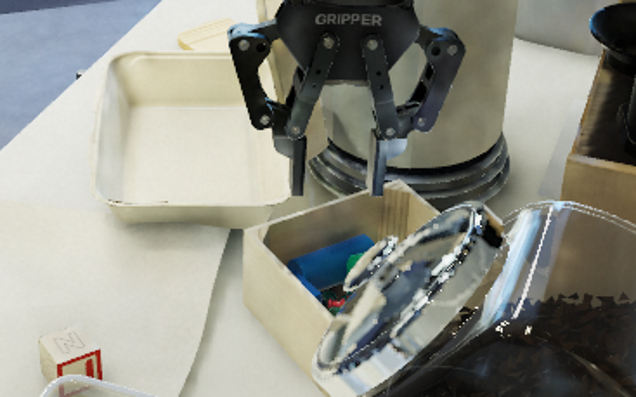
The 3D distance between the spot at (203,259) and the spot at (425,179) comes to 18.5 cm.
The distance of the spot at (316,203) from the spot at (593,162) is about 34.8 cm.
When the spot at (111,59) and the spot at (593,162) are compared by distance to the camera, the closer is the spot at (593,162).
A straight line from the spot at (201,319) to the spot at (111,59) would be 32.3 cm long.
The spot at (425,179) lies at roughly 100.8 cm from the camera.
